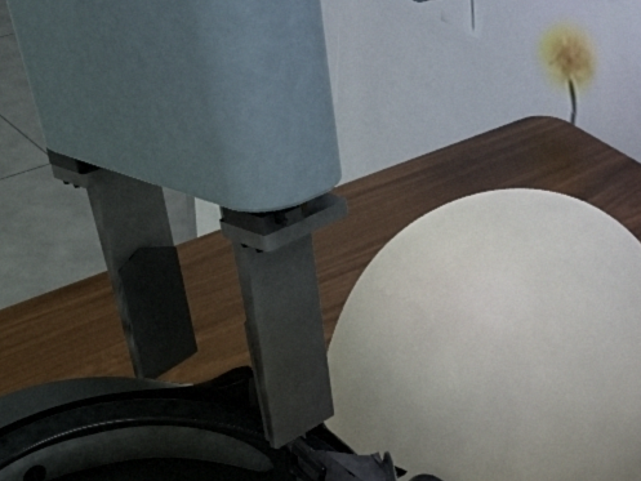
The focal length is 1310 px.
From where the picture was taken, the cream helmet at (x=587, y=446) is about 67.1 cm away.
From where the picture was taken, the spot at (x=188, y=150) is about 45.4 cm away.
From where the picture was taken, the spot at (x=214, y=92) is about 42.8 cm away.
